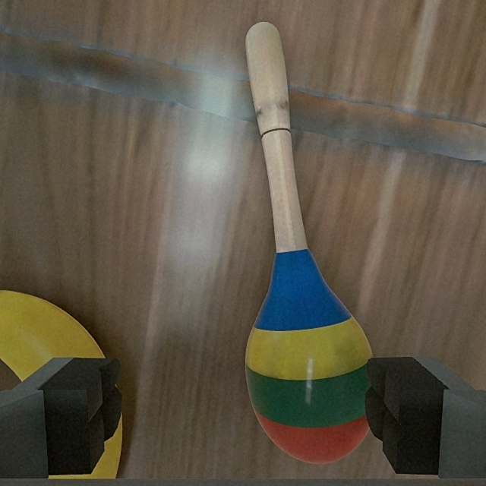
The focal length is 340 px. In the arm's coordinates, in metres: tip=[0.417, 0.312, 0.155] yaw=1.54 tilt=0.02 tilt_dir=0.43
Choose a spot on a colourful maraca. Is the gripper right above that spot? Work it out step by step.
Colourful maraca: pixel (307, 340)
Going straight down, the gripper lands at: (241, 288)
Offset right in the picture ~ 0.024 m
Offset up in the picture ~ -0.008 m
Picture right, in the arm's axes = (cos(yaw), sin(yaw)) = (cos(1.54), sin(1.54)) = (0.031, 1.000)
Picture up, in the arm's axes = (-sin(yaw), cos(yaw)) = (-1.000, 0.031)
Move = offset right * picture right + offset up * picture up = 0.024 * (0.031, 1.000) + (-0.008) * (-1.000, 0.031) = (0.009, 0.024) m
New position = tip + move = (0.417, 0.312) + (0.009, 0.024) = (0.426, 0.336) m
Length of the move = sqrt(0.009**2 + 0.024**2) = 0.026 m
Lined up (within 0.02 m)? 0.026 >= 0.02, so no
